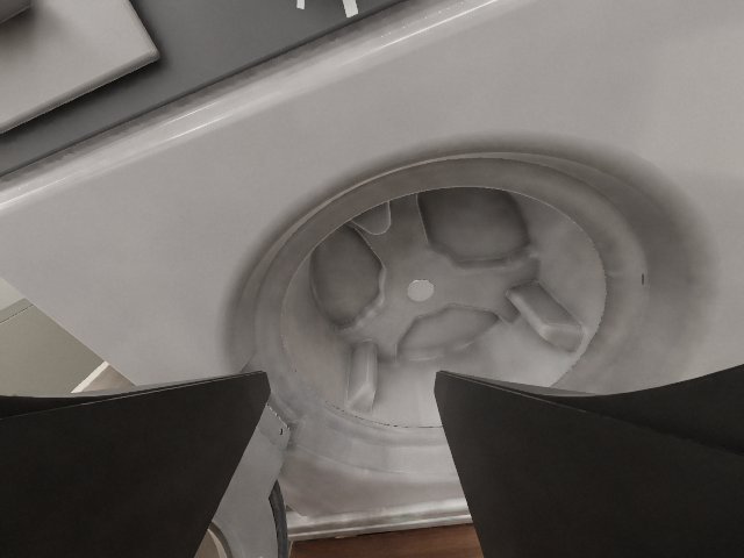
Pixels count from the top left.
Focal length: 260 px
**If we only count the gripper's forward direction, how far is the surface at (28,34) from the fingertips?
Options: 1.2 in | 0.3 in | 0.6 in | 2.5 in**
1.2 in

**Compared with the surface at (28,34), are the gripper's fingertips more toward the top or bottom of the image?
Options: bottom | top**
bottom

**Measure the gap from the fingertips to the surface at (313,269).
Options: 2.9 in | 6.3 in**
6.3 in

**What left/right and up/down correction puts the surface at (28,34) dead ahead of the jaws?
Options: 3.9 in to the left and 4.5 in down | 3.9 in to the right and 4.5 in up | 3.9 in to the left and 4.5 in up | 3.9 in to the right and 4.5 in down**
3.9 in to the left and 4.5 in up

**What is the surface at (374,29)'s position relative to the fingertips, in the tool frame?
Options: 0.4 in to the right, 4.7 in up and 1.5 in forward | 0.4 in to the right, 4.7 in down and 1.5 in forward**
0.4 in to the right, 4.7 in up and 1.5 in forward

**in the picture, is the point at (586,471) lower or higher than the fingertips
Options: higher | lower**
lower

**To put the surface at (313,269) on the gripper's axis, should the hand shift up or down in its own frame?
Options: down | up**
down

